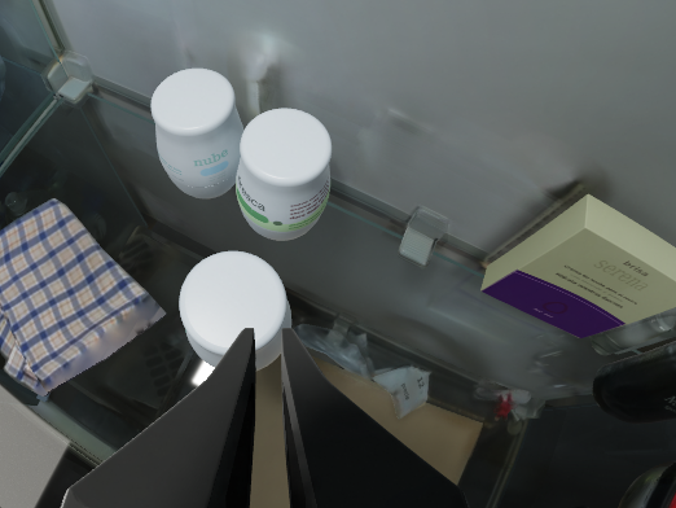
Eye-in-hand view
**gripper aperture needed for the white roll-on bottle @ (295, 154)?**
Approximately 2 inches

**how big is the white roll-on bottle @ (295, 154) lengthwise**
Approximately 3 inches

**What's the camera depth reading for the white roll-on bottle @ (295, 154)?**
Approximately 8 inches

**Depth reading at the blue checked cloth @ (55, 325)?**
Approximately 9 inches

